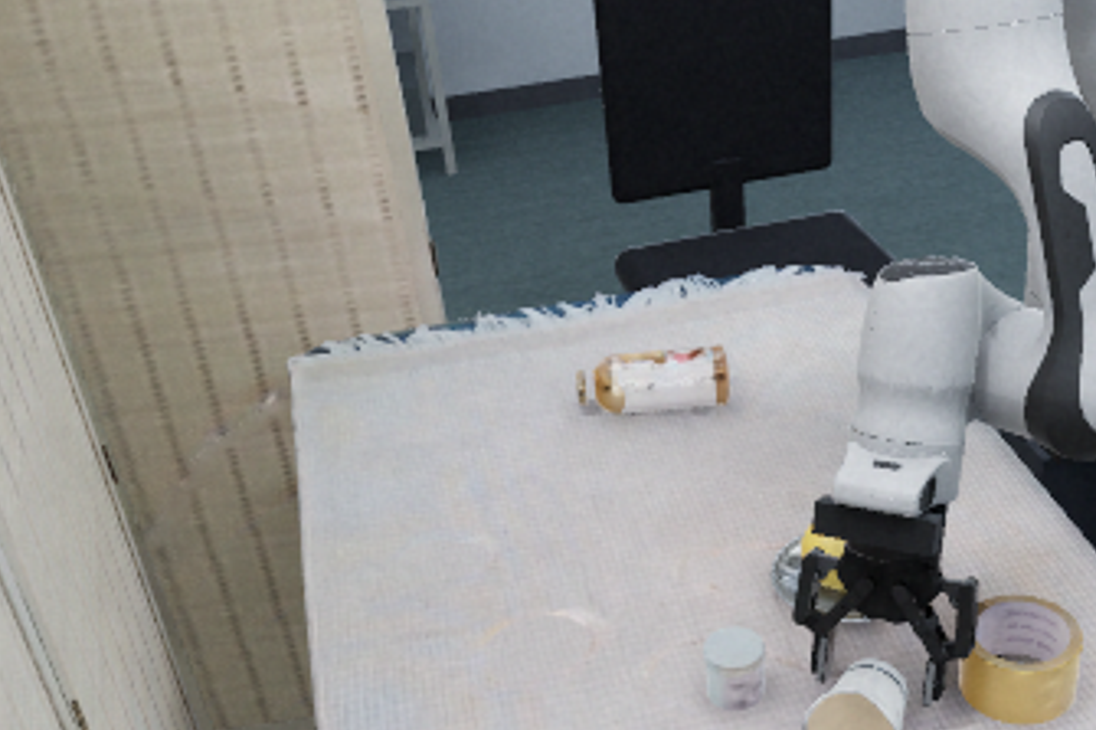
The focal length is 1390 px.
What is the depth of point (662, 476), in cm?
141.9
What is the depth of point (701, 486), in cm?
140.1
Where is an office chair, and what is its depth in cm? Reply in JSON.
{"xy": [727, 80], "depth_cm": 250.7}
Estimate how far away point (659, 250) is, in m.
2.57
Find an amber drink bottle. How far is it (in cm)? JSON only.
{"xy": [662, 368], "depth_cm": 149.0}
